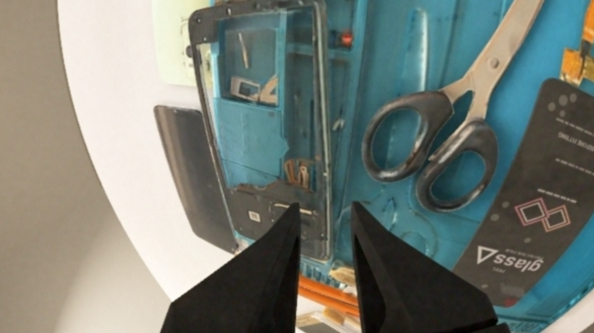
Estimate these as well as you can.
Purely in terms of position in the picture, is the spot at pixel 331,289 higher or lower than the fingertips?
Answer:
lower
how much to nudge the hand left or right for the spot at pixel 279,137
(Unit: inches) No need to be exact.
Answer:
1 inch to the left
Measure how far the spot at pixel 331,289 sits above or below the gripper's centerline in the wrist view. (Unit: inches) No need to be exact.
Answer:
5 inches down
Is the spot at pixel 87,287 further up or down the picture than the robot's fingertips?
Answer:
down
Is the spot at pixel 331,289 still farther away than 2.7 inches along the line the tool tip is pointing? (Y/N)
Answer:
N
